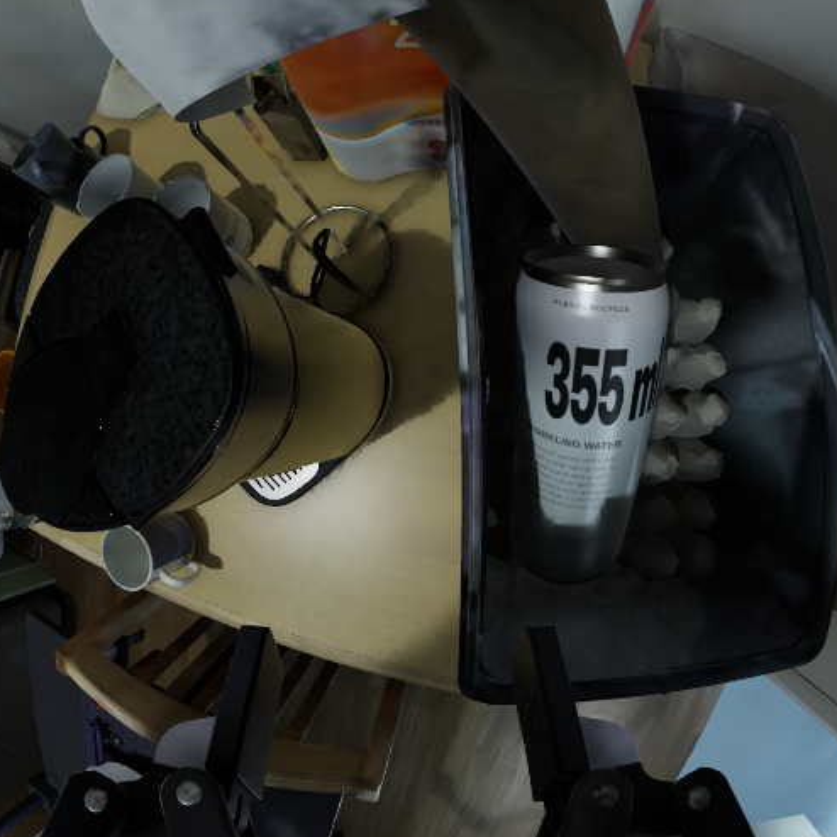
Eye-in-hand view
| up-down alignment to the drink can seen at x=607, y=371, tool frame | 4.2 centimeters up |
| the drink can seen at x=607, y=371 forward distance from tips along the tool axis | 6.4 centimeters |
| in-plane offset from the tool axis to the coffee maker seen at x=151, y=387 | 11.2 centimeters left, 1.5 centimeters up |
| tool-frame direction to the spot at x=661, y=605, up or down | down |
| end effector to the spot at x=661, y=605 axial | 4.8 centimeters |
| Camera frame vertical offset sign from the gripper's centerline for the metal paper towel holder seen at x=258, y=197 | up |
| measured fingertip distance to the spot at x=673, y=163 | 22.3 centimeters |
